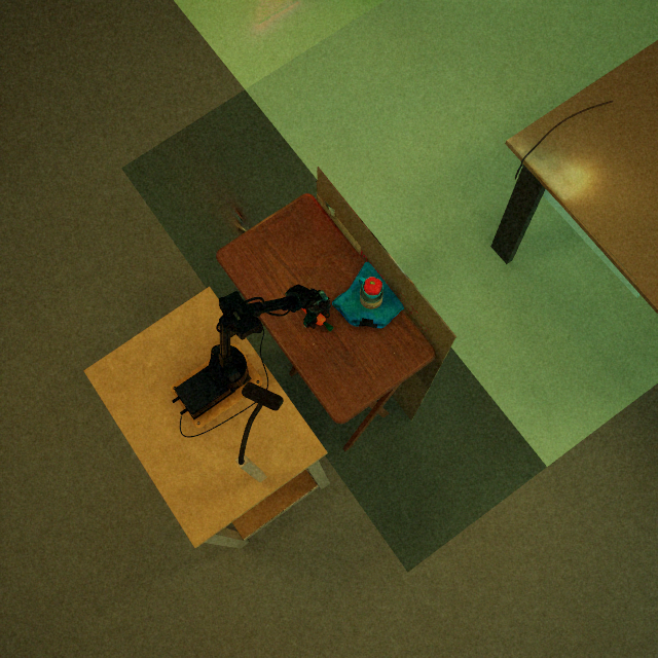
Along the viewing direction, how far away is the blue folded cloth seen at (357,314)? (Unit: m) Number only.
2.12
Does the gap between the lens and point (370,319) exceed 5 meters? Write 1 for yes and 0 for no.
0
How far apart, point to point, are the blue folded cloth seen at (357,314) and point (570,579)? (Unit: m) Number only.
1.21
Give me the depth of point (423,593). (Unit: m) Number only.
2.58
